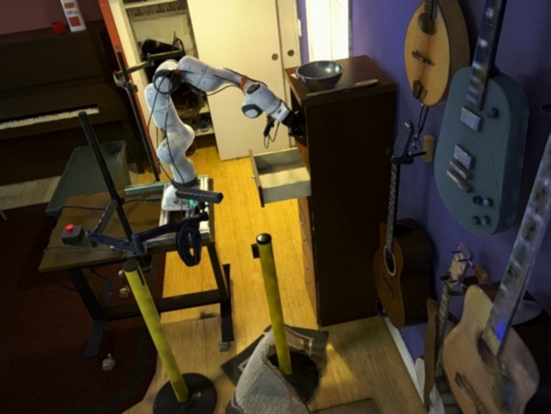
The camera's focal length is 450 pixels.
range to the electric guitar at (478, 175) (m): 1.13
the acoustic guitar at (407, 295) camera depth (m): 1.87
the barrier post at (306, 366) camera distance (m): 2.50
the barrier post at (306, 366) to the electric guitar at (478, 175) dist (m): 1.70
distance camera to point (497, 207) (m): 1.09
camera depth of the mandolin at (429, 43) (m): 1.36
